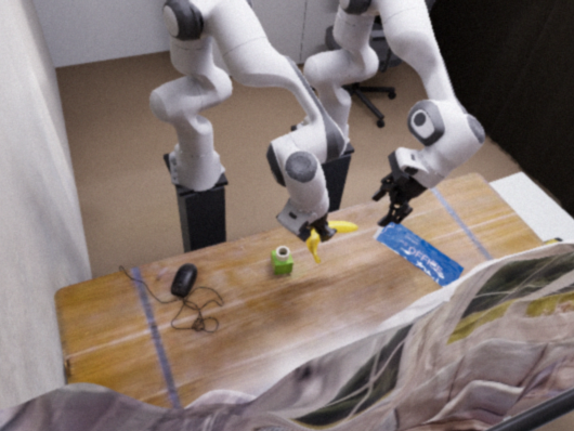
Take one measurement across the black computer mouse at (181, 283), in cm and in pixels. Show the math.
Physical size ≈ 10.7 cm
Edge pixels: (176, 295), (192, 263)
Size in pixels = √((192 - 176)² + (295 - 263)²) = 36 px
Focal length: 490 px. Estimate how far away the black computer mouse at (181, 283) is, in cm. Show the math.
Distance from the camera = focal length × physical size / size in pixels = 490 × 10.7 / 36 = 145.6 cm
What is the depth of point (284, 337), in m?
1.331
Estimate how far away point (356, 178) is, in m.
3.028
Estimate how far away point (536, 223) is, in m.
2.475
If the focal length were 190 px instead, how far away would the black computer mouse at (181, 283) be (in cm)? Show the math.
Distance from the camera = focal length × physical size / size in pixels = 190 × 10.7 / 36 = 56.5 cm
